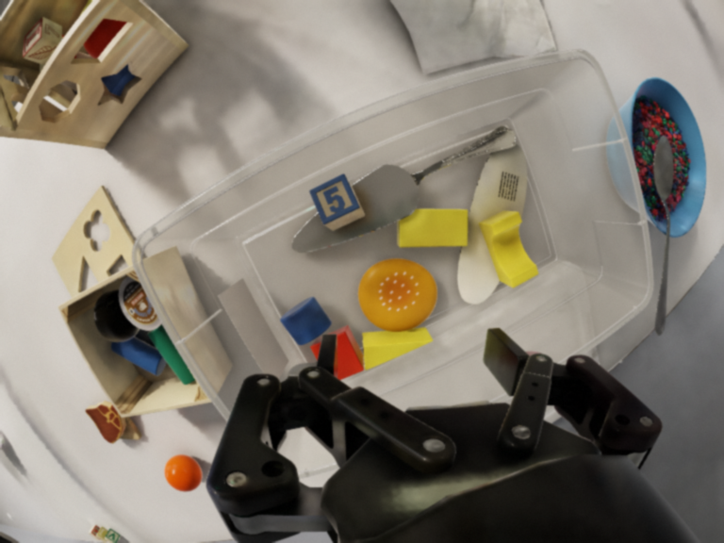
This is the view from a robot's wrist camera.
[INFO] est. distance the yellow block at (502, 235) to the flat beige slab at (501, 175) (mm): 57
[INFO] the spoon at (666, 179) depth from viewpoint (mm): 220
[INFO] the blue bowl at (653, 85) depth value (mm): 191
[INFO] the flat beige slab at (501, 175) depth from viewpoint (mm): 259
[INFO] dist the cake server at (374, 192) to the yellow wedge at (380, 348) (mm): 130
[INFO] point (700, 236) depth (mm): 290
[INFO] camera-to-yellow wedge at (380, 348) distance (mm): 260
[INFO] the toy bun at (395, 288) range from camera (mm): 264
